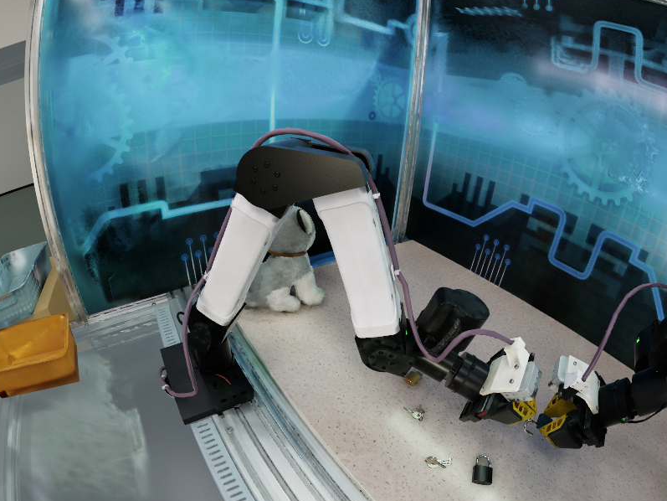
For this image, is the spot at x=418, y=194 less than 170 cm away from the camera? yes
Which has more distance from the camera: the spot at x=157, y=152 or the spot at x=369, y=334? the spot at x=157, y=152
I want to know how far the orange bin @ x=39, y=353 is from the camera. ~44 cm
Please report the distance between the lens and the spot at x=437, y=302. ~34 cm
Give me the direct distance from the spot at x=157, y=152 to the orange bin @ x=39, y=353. ~53 cm
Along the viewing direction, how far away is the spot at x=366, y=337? ~36 cm
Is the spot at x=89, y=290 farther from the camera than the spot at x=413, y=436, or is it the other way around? the spot at x=89, y=290
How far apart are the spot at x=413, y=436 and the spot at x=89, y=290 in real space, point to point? ~76 cm
